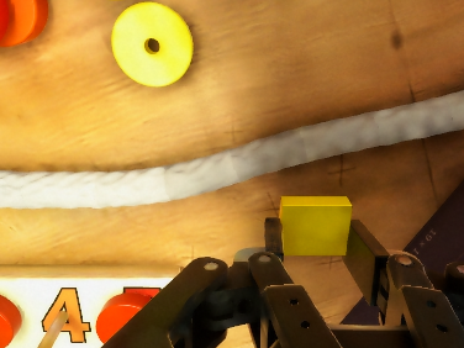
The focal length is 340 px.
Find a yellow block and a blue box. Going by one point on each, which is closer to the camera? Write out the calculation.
Yellow block: at (298, 217), depth: about 15.4 cm
Blue box: at (436, 240), depth: about 18.4 cm
Comparison: 15.4 < 18.4
Closer: yellow block
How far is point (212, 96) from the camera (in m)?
0.171
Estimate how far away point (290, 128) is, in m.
0.177
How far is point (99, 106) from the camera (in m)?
0.171
